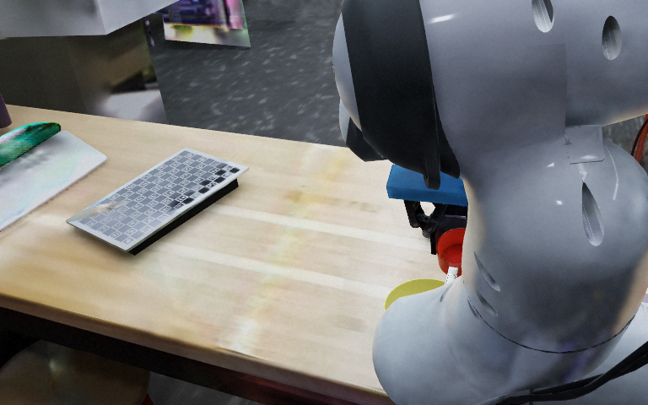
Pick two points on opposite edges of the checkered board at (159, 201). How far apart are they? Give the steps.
Physical size ≈ 30.2 cm
Edges: (98, 238), (227, 160)
Size in the image = √((227 − 98)² + (238 − 160)²) = 151 px
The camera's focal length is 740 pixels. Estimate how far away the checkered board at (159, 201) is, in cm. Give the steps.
Depth = focal length × physical size / size in the image = 740 × 30.2 / 151 = 148.0 cm
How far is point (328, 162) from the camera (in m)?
1.510
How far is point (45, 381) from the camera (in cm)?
150.8
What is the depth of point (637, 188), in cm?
36.8
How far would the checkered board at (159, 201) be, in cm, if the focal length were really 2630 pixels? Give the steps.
Depth = focal length × physical size / size in the image = 2630 × 30.2 / 151 = 526.0 cm
